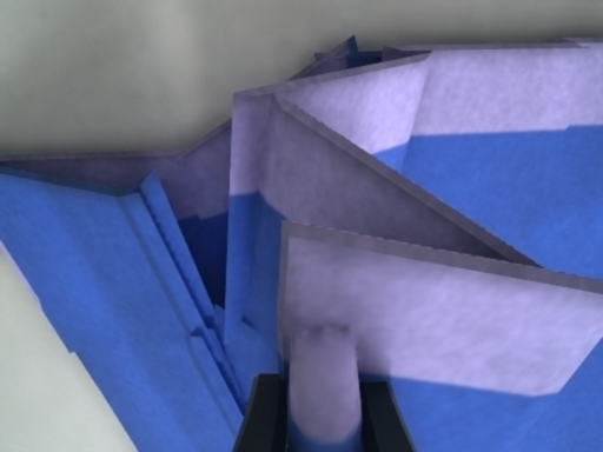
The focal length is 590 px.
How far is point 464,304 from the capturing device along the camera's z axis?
0.098m

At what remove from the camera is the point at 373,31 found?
188 mm

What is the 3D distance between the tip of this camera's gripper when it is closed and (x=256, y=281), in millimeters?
59

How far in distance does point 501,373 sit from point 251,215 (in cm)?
7.8

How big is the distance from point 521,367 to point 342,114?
0.277ft

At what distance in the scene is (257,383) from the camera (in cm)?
10.9

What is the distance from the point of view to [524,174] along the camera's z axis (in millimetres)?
206

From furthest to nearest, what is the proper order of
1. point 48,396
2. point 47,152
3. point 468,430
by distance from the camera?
point 48,396 → point 47,152 → point 468,430

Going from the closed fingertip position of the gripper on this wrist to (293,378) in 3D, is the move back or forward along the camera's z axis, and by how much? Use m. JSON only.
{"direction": "back", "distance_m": 0.018}

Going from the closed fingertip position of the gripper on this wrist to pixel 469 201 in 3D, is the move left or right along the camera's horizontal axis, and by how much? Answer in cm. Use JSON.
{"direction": "right", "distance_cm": 5.5}

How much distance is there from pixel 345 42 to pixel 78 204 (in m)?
0.095

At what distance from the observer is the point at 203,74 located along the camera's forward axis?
0.616 feet

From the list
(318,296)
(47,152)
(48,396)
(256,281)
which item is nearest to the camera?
(318,296)

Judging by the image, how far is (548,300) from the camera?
9.8cm

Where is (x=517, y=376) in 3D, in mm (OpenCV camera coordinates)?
(40, 28, 109)

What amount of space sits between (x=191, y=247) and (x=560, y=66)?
137 millimetres

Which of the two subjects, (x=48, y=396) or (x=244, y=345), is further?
(x=48, y=396)

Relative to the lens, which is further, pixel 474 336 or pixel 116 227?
pixel 116 227

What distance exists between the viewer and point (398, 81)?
17.2cm

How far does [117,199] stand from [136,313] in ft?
0.148

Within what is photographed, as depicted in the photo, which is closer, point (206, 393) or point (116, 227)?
point (116, 227)

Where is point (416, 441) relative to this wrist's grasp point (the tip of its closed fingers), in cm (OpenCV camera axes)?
(2.0, 0.9, 0.5)

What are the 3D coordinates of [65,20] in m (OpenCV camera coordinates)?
(-0.070, -0.061, 0.176)

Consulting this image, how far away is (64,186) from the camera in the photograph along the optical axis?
0.170 metres

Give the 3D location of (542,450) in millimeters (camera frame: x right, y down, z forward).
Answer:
(112, 104, 275)

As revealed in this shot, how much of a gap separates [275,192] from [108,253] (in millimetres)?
63

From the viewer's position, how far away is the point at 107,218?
0.560ft
